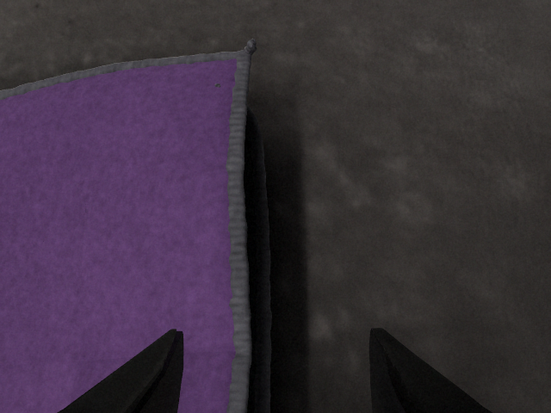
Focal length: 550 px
camera-to-spot at <305, 49> distance - 249 millimetres
camera-to-spot at <59, 395> distance - 176 millimetres
camera-to-spot at <455, 139> distance - 232 millimetres
camera-to-spot at <472, 188> distance - 224 millimetres
camera-to-spot at <181, 332> distance - 120 millimetres
camera-to-spot at <294, 390> distance - 194 millimetres
the spot at <344, 336> depth (from camera) - 201 millimetres
direct distance the spot at <305, 49>–the spot at <344, 336> - 129 millimetres
